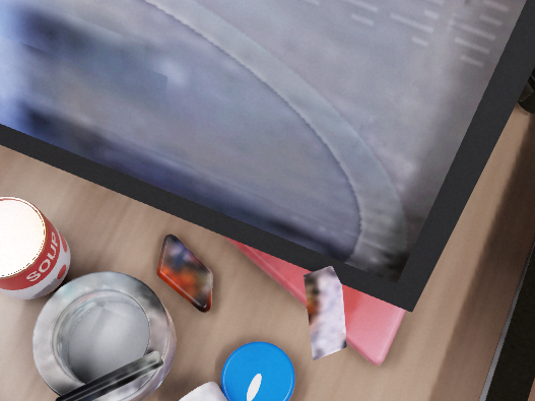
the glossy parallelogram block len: 7 centimeters
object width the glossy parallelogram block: 3 centimeters
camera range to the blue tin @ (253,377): 67 centimeters
